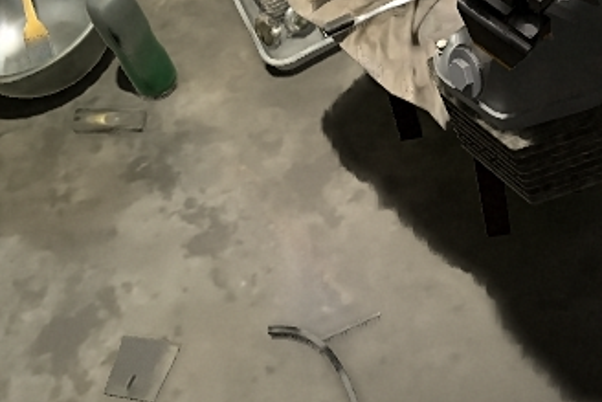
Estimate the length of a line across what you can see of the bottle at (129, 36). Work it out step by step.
Physical span: about 6.2 cm
Edge pixels: (110, 48), (150, 24)
Span in the image = sqrt((150 - 110)^2 + (48 - 24)^2) = 47 px
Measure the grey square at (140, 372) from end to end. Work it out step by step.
Physical span: about 7.6 cm
Edge pixels: (132, 399), (152, 337)
Span in the image = sqrt((152 - 132)^2 + (399 - 337)^2) = 65 px
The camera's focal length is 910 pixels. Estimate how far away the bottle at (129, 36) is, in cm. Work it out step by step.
Distance = focal length * physical span / span in the image = 910 * 6.2 / 47 = 120.0 cm
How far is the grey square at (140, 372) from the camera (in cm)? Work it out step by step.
Distance = focal length * physical span / span in the image = 910 * 7.6 / 65 = 106.4 cm
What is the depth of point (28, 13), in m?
1.376
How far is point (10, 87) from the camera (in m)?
1.277
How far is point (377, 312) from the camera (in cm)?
106.6
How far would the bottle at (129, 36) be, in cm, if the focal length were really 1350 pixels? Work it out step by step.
Distance = focal length * physical span / span in the image = 1350 * 6.2 / 47 = 178.1 cm
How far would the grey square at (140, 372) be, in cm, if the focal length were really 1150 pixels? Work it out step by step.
Distance = focal length * physical span / span in the image = 1150 * 7.6 / 65 = 134.5 cm
